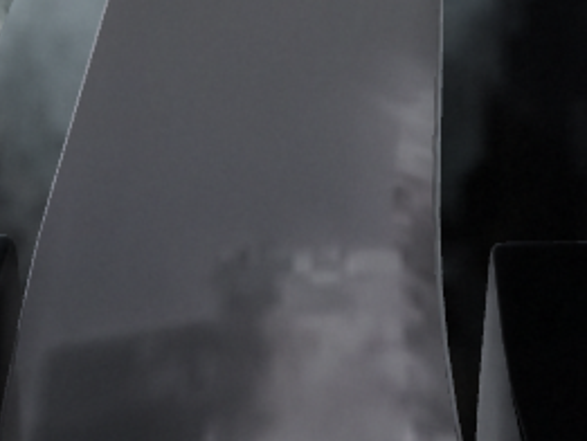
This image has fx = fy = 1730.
Input: For this image, determine the depth of the spot at pixel (311, 232). Answer in centimetres. Reply in plain English.
Output: Measured from the camera, the spot at pixel (311, 232) is 9.1cm away.
Input: is the spot at pixel (489, 372) behind the spot at pixel (462, 187) depth-wise
Output: No
Input: Estimate how far from the lens the spot at pixel (502, 262) is. Answer in centimetres. Reply in plain English.
Output: The camera is separated from the spot at pixel (502, 262) by 9.1cm.
Input: I'm trying to figure out if the spot at pixel (7, 109) or the spot at pixel (338, 343) is closer to the camera. Which? Reply in plain English.
Output: Between the spot at pixel (7, 109) and the spot at pixel (338, 343), the lens is nearest to the spot at pixel (338, 343).
Input: Depth reading at the spot at pixel (498, 219) in centimetres? Reply in plain English.
Output: From the lens, the spot at pixel (498, 219) is about 16.1cm away.
Input: Find the distance between the spot at pixel (489, 372) and the spot at pixel (338, 343). Answer in centimetres. Reply in plain English.
Output: Taking depth into account, the spot at pixel (489, 372) and the spot at pixel (338, 343) are 1.0cm apart.
Input: How far would I have to move to get from the spot at pixel (498, 219) to the spot at pixel (311, 232) in a straight line in centimetres? Reply in plain English.
Output: Taking depth into account, the spot at pixel (498, 219) and the spot at pixel (311, 232) are 7.2cm apart.
